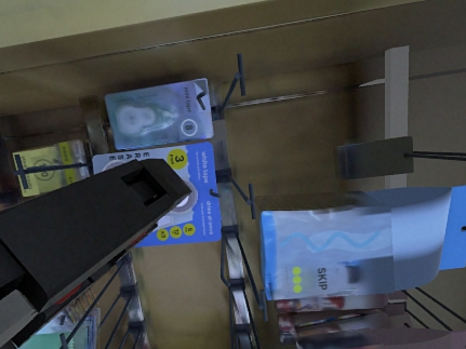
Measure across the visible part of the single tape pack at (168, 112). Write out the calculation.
Physical size ≈ 15.6 cm
Edges: (109, 120), (210, 107)
Size in pixels = √((210 - 109)² + (120 - 107)²) = 102 px
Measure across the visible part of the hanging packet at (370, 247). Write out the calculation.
Physical size ≈ 13.4 cm
Edges: (367, 191), (373, 293)
Size in pixels = √((373 - 367)² + (293 - 191)²) = 102 px
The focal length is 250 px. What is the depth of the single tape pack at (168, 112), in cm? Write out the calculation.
Depth = focal length · physical size / size in pixels = 250 · 15.6 / 102 = 38.2 cm
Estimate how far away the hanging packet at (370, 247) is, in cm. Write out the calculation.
Depth = focal length · physical size / size in pixels = 250 · 13.4 / 102 = 32.8 cm
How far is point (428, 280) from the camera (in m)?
0.323
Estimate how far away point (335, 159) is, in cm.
42.2
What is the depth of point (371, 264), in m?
0.311
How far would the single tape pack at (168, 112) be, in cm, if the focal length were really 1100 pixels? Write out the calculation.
Depth = focal length · physical size / size in pixels = 1100 · 15.6 / 102 = 168.2 cm
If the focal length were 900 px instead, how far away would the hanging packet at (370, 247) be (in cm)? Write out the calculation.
Depth = focal length · physical size / size in pixels = 900 · 13.4 / 102 = 118.2 cm
